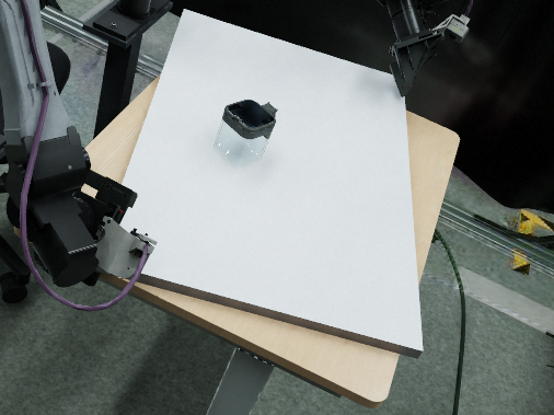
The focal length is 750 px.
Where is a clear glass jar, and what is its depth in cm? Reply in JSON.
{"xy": [242, 150], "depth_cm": 127.6}
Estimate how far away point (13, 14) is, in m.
0.77
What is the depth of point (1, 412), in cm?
160.8
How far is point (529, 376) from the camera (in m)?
2.12
